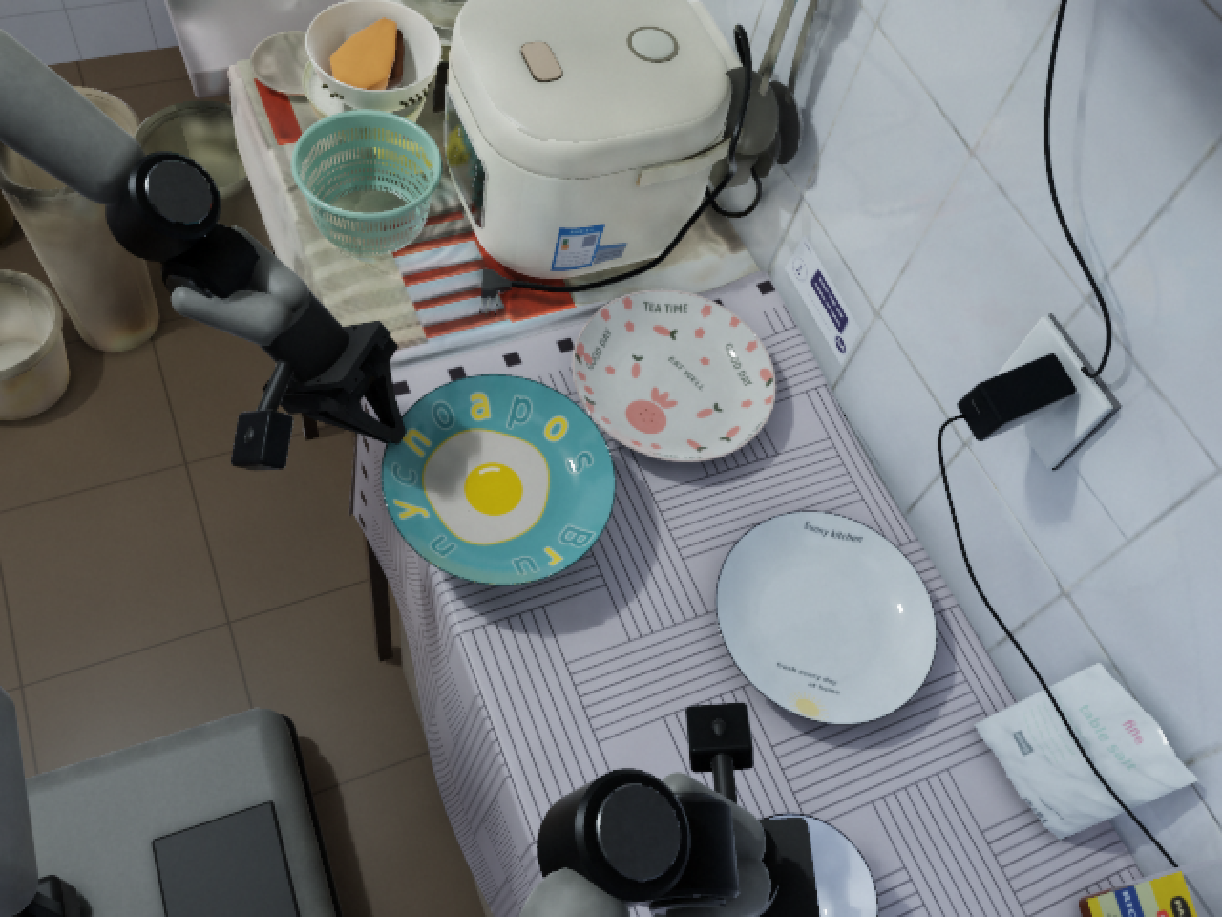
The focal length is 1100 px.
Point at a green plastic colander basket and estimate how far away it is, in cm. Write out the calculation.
Location: (342, 121)
Edges: (309, 210), (437, 146)
Span in pixels = sqrt((437 - 309)**2 + (210 - 146)**2) = 143 px
True span ~ 14.0 cm
Distance from the camera = focal length * true span / span in pixels = 1100 * 14.0 / 143 = 107.7 cm
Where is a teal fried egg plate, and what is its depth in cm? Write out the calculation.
Location: (487, 474)
Edges: (381, 480), (616, 480)
Span in pixels = 616 - 381 = 235 px
True span ~ 19.7 cm
Distance from the camera = focal length * true span / span in pixels = 1100 * 19.7 / 235 = 92.2 cm
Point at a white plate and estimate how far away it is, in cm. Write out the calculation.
Location: (860, 642)
Edges: (743, 535), (909, 700)
Span in pixels = sqrt((909 - 743)**2 + (700 - 535)**2) = 234 px
True span ~ 19.7 cm
Distance from the camera = focal length * true span / span in pixels = 1100 * 19.7 / 234 = 92.6 cm
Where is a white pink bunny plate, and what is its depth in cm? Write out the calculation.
Location: (684, 375)
Edges: (572, 376), (774, 376)
Span in pixels = 774 - 572 = 202 px
True span ~ 19.8 cm
Distance from the camera = focal length * true span / span in pixels = 1100 * 19.8 / 202 = 107.8 cm
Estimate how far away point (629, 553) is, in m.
0.987
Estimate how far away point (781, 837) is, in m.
0.701
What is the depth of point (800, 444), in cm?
107.4
